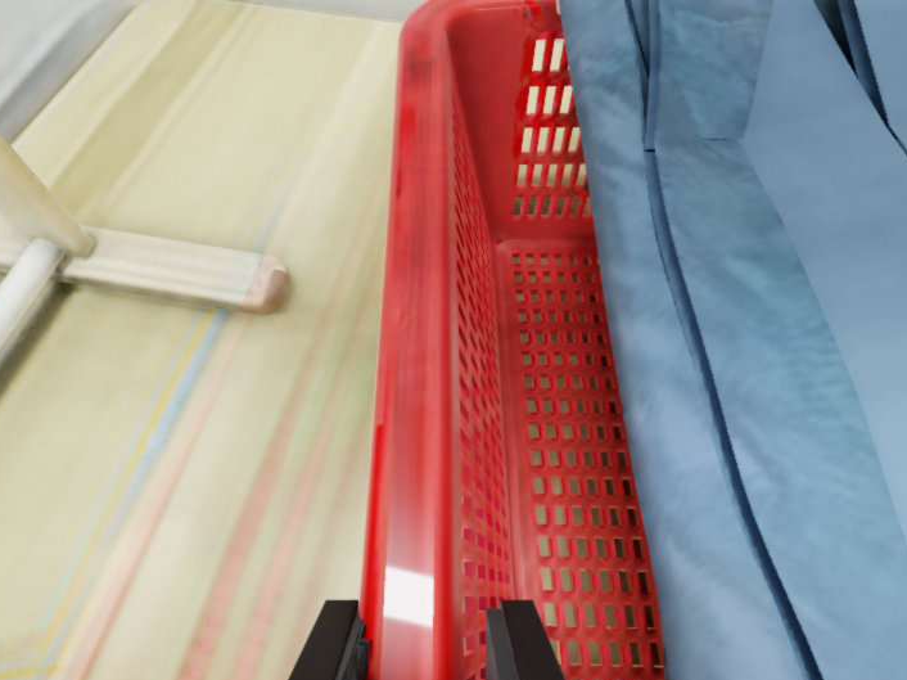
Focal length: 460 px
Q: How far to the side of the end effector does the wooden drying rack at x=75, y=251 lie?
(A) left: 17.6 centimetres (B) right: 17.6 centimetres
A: A
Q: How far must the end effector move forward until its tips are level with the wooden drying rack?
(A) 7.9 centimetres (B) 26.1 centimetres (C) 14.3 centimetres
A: C
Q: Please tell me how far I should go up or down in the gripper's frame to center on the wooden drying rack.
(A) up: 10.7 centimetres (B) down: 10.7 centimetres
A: A
